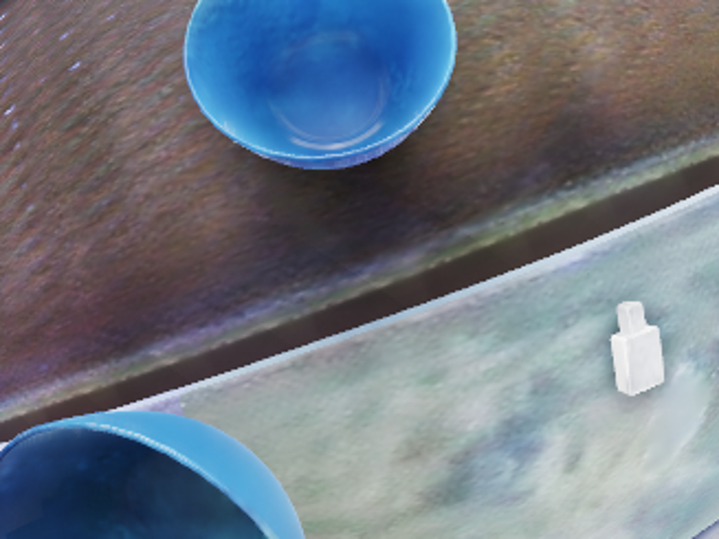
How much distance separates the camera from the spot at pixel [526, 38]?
Roughly 18.2 cm.
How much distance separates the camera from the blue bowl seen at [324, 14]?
Roughly 17.0 cm.
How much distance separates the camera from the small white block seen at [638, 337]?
Roughly 14.1 cm.
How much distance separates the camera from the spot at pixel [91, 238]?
Roughly 18.2 cm.
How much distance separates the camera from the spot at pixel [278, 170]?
Roughly 18.2 cm.
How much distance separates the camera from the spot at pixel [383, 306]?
Roughly 18.0 cm.
